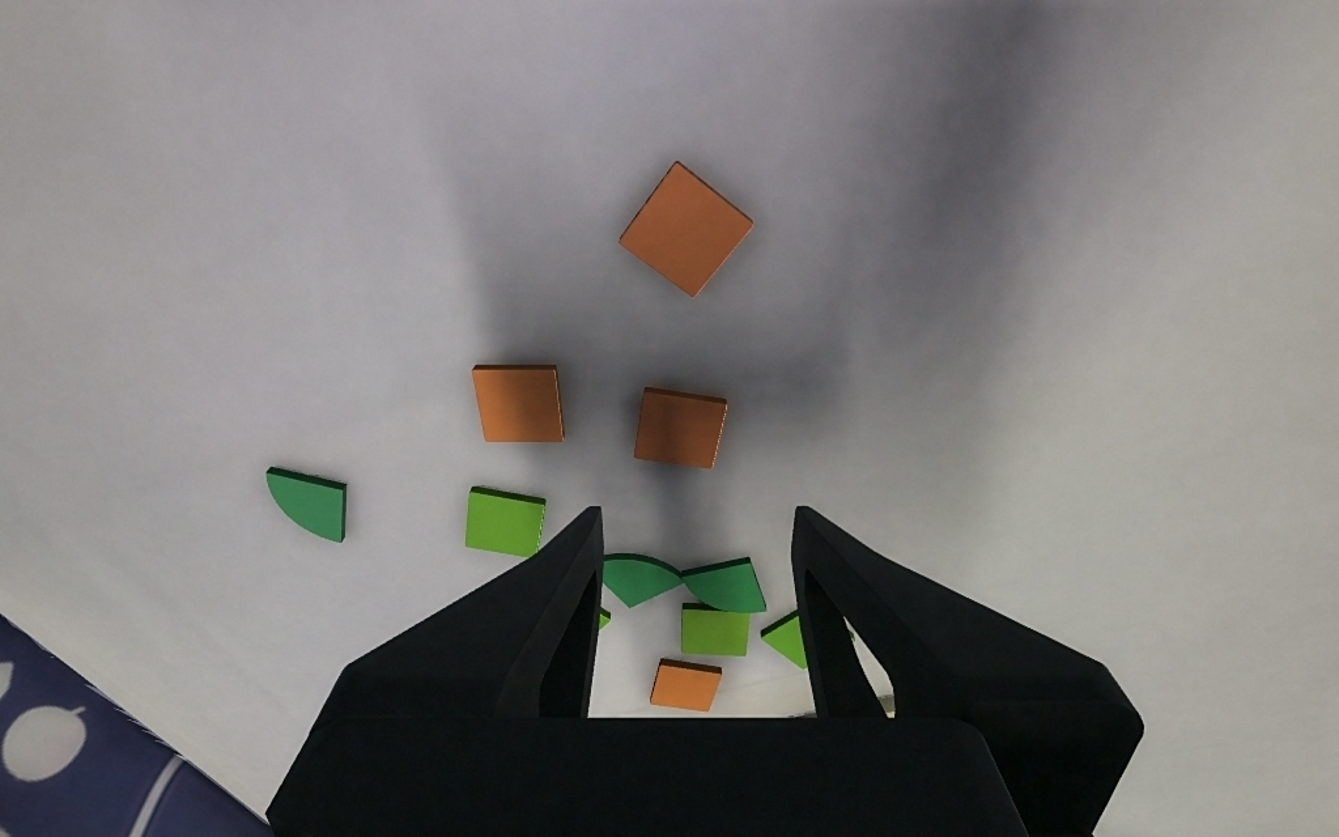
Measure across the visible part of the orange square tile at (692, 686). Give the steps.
Real size ≈ 2.6 cm
Edge pixels: (655, 680), (716, 690)
Size in the image = sqrt((716 - 655)^2 + (690 - 680)^2) = 62 px
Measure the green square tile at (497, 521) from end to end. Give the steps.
Real size ≈ 2.6 cm
Edge pixels: (466, 516), (541, 528)
Size in the image = sqrt((541 - 466)^2 + (528 - 516)^2) = 76 px
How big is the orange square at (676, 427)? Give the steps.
Real size ≈ 2.6 cm
Edge pixels: (639, 422), (720, 434)
Size in the image = sqrt((720 - 639)^2 + (434 - 422)^2) = 82 px
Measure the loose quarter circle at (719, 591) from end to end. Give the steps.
Real size ≈ 2.3 cm
Edge pixels: (696, 596), (758, 583)
Size in the image = sqrt((758 - 696)^2 + (596 - 583)^2) = 63 px
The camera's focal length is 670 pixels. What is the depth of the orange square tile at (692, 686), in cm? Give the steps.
Distance = focal length * real size / size in the image = 670 * 2.6 / 62 = 28.1 cm
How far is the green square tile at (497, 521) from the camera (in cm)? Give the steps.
Distance = focal length * real size / size in the image = 670 * 2.6 / 76 = 22.9 cm
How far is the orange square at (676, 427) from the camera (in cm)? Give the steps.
Distance = focal length * real size / size in the image = 670 * 2.6 / 82 = 21.2 cm
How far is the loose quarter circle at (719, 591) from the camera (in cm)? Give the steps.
Distance = focal length * real size / size in the image = 670 * 2.3 / 63 = 24.5 cm
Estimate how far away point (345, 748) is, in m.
0.07
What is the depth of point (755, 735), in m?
0.07
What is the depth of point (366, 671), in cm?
7.4
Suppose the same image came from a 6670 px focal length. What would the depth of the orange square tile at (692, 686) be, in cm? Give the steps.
Distance = focal length * real size / size in the image = 6670 * 2.6 / 62 = 279.7 cm
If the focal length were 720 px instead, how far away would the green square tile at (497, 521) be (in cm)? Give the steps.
Distance = focal length * real size / size in the image = 720 * 2.6 / 76 = 24.6 cm
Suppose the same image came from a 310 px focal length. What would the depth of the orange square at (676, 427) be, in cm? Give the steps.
Distance = focal length * real size / size in the image = 310 * 2.6 / 82 = 9.8 cm
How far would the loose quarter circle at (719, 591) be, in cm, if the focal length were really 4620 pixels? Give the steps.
Distance = focal length * real size / size in the image = 4620 * 2.3 / 63 = 168.7 cm
